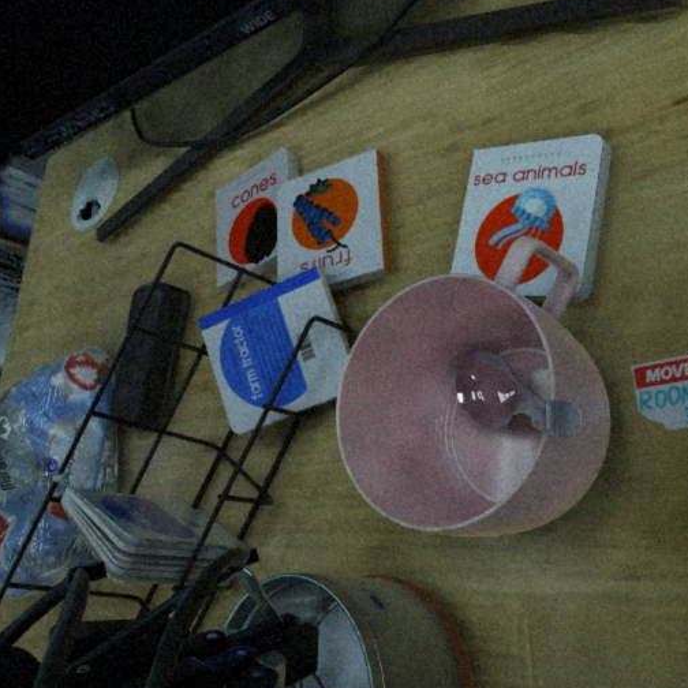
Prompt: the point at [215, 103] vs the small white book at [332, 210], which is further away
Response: Looks like the point at [215, 103].

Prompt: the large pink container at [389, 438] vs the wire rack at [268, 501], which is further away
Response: Looks like the wire rack.

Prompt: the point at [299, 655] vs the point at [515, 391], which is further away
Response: Looks like the point at [515, 391].

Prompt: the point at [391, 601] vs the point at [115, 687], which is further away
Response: Looks like the point at [391, 601].

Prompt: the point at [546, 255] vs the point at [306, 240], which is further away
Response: Looks like the point at [306, 240].

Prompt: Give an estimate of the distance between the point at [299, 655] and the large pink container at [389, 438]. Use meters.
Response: Close to 0.130 m.

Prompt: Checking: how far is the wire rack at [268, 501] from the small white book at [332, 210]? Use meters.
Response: That's roughly 0.213 m.

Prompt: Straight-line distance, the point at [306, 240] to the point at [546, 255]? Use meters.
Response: Roughly 0.232 m in a straight line.

